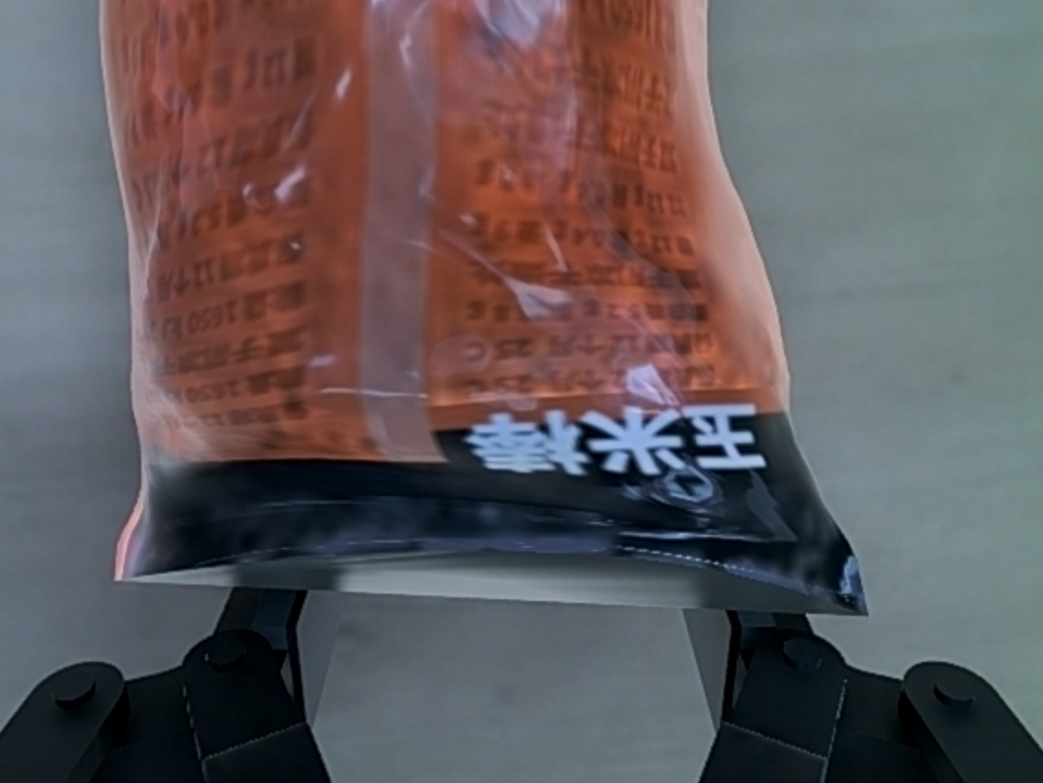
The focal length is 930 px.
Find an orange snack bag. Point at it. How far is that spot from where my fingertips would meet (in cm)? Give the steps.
Where the fingertips would meet: pixel (512, 540), depth ≈ 17.0 cm
Orange snack bag: pixel (358, 307), depth ≈ 10.7 cm
Ahead = object depth − fingertip depth = 10.7 − 17.0 = -6.3 cm
Right of the fingertips ≈ -1.8 cm
Down from the fingertips ≈ -4.2 cm
Distance = √(ahead² + right² + down²) = √((-6.3)² + (-1.8)² + (-4.2)²) = 7.8 cm
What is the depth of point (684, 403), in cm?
11.6
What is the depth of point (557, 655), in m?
0.213
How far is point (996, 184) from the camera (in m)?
0.176
